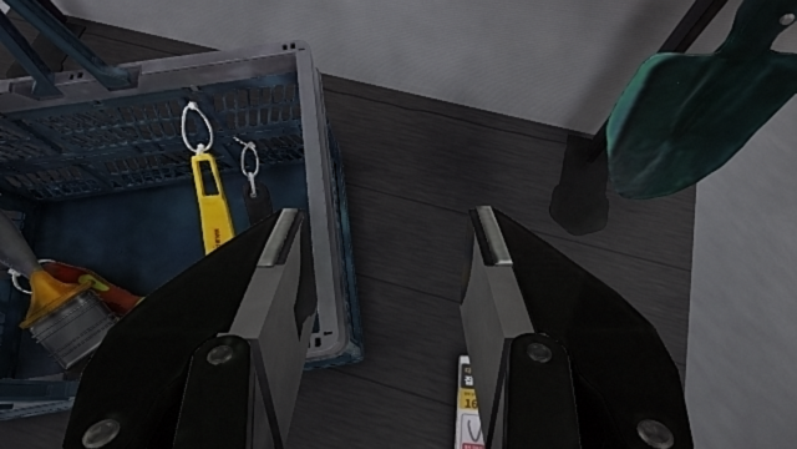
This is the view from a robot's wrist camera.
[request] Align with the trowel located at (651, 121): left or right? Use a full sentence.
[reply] The trowel located at (651, 121) is positioned to the gripper's right.
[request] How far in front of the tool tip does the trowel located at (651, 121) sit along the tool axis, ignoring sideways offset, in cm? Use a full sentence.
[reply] Along the gripper's pointing direction, the trowel located at (651, 121) lies ahead of the fingertips by 11.0 centimeters.
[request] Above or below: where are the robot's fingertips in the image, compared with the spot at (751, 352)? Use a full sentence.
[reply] The robot's fingertips appear above the spot at (751, 352) in the image.
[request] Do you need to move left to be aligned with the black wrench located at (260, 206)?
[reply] Yes
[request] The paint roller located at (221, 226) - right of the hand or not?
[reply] No
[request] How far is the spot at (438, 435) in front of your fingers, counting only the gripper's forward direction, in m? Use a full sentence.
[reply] The approach depth from the fingertips to the spot at (438, 435) is about 0.121 meters.
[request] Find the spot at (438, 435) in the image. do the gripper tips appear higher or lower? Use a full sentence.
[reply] The gripper tips are higher in the image.
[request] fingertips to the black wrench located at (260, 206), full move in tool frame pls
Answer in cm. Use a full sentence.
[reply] It's 10.9 centimeters to the left, 11.0 centimeters down and 22.7 centimeters forward.
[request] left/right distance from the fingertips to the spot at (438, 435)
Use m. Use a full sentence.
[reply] The lateral shift required before the jaws line up with the spot at (438, 435) is 0.034 meters to the right.
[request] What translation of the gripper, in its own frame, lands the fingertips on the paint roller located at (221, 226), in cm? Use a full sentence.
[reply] Move the gripper 12.9 centimeters to the left, 10.7 centimeters down and 19.2 centimeters forward.
